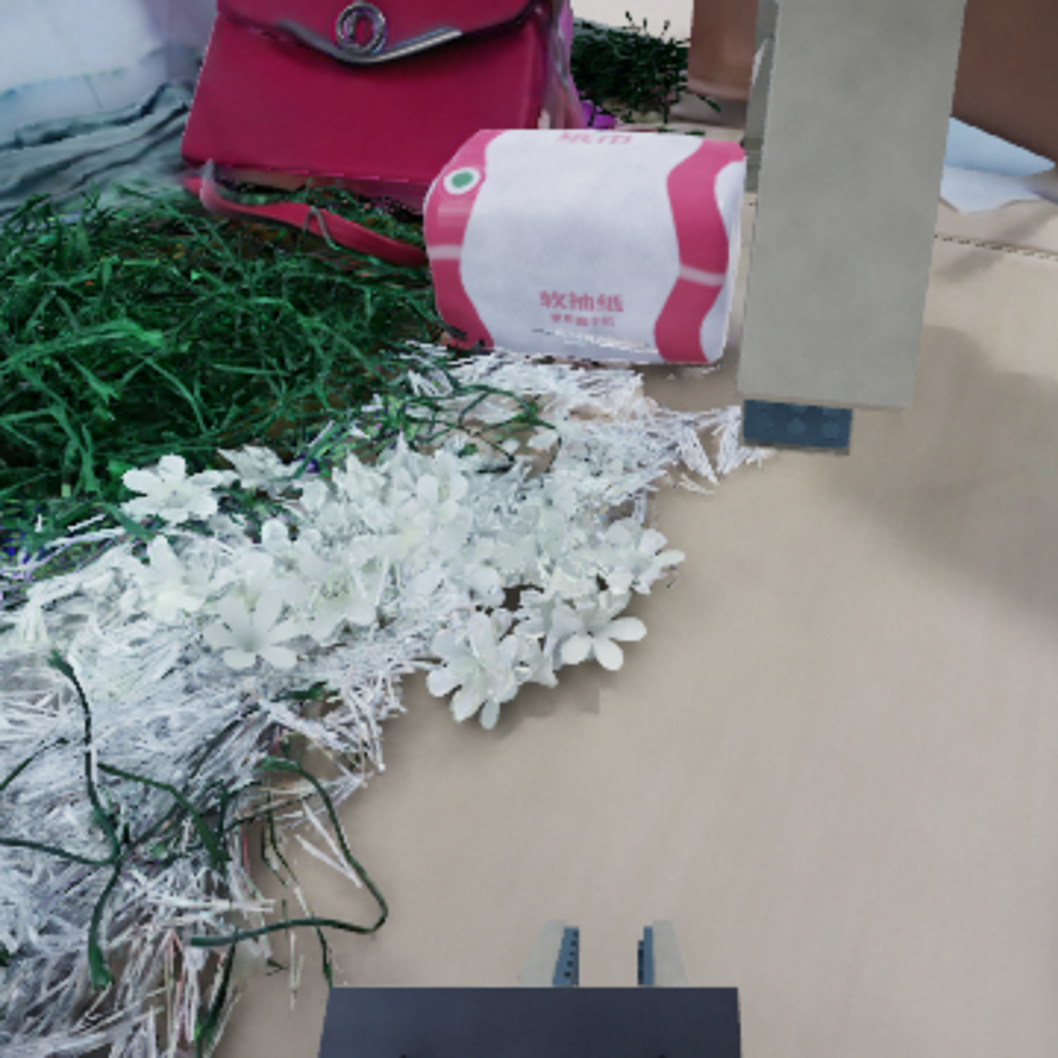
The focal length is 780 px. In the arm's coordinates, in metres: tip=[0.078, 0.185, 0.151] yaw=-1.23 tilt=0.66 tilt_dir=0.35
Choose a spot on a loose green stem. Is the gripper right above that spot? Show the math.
Loose green stem: at (274, 765)
Going straight down, the gripper lands at: (618, 1029)
Error right in the picture ≈ -0.108 m
Error up in the picture ≈ 0.069 m
Picture right, in the arm's axes = (cos(yaw), sin(yaw)) = (cos(-1.23), sin(-1.23)) = (0.334, -0.942)
Picture up, in the arm's axes = (-sin(yaw), cos(yaw)) = (0.942, 0.334)
Move = error right × picture right + error up × picture up = -0.108 × (0.334, -0.942) + 0.069 × (0.942, 0.334) = (0.029, 0.125) m
New position = tip + move = (0.078, 0.185) + (0.029, 0.125) = (0.107, 0.310) m
Distance to move = √(0.029² + 0.125²) = 0.128 m
Lined up (within 0.02 m)? 0.128 ≥ 0.02, so no
